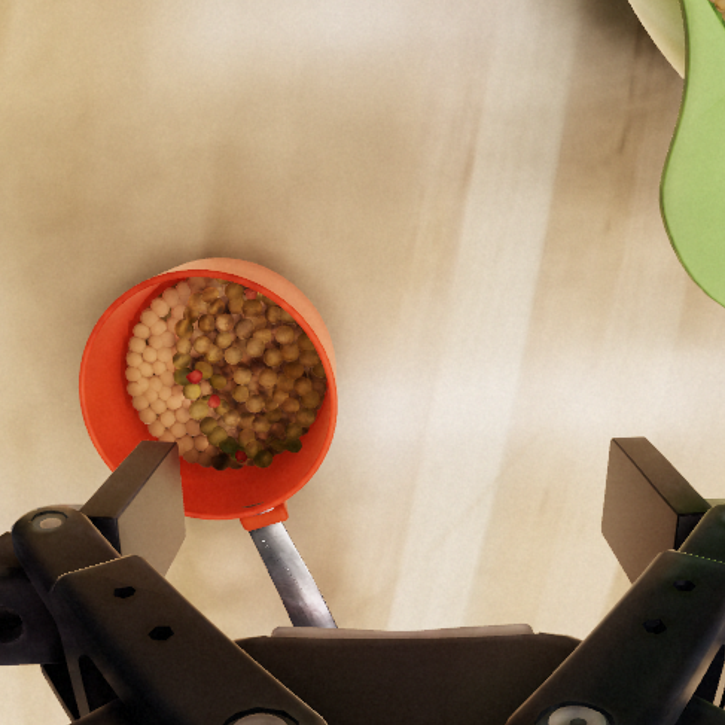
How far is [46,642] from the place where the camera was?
99 mm

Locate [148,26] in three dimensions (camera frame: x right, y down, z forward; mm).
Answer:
(-68, -103, 211)

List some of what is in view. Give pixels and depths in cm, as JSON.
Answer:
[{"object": "small round grains", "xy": [186, 355], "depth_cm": 22.5}]

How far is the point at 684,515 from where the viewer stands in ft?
0.352

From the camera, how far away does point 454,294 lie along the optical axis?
0.234m

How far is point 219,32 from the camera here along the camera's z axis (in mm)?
212

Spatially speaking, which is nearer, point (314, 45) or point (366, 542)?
point (314, 45)

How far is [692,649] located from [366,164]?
184 mm

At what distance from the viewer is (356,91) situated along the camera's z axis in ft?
0.714

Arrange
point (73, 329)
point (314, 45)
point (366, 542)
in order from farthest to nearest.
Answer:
1. point (366, 542)
2. point (73, 329)
3. point (314, 45)

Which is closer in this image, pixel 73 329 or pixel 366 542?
pixel 73 329

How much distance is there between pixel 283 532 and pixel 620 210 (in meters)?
0.144

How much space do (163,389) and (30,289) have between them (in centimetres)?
5.7

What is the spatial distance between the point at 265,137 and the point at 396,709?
18.6 cm

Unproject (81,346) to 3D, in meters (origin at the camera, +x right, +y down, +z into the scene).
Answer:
(-0.093, -0.004, 0.236)

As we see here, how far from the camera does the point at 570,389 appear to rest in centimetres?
24.3

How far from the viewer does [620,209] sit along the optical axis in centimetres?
22.8

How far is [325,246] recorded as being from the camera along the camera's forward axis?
9.03 inches
